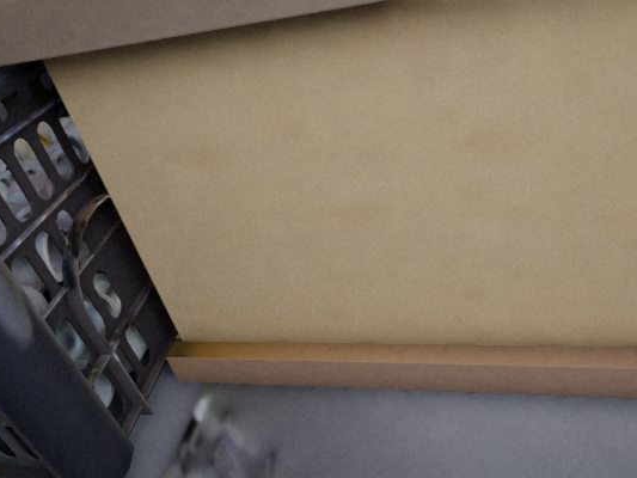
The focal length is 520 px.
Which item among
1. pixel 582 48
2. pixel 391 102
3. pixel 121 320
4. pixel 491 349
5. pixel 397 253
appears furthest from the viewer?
pixel 121 320

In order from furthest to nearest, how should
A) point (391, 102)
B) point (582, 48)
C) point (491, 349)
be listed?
point (491, 349) > point (391, 102) > point (582, 48)

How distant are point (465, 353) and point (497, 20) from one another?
0.598ft

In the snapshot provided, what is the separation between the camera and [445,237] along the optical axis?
0.264m

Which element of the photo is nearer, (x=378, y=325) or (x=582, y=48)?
(x=582, y=48)

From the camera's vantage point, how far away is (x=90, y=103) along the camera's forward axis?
256mm

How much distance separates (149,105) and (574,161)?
0.196 metres

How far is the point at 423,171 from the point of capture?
0.244 metres

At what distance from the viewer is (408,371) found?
0.310 metres

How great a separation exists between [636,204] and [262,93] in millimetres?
175

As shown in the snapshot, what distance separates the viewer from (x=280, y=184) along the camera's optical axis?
0.264 meters

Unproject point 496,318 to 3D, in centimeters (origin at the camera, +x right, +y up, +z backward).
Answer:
(9.9, -4.4, -29.1)

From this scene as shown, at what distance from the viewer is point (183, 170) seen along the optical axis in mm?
270

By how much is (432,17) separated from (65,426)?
26.4cm

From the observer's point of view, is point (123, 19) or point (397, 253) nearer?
point (123, 19)

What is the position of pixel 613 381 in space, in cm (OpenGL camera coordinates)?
(15.9, -7.7, -28.3)

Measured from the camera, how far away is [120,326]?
33.0 centimetres

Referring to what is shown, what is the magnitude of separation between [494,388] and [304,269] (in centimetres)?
13.1

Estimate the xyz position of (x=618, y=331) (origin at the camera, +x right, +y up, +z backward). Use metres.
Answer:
(0.160, -0.049, -0.281)

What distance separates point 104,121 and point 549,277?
239 millimetres

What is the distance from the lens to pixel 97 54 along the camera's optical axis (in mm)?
239

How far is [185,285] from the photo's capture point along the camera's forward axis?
0.322 m
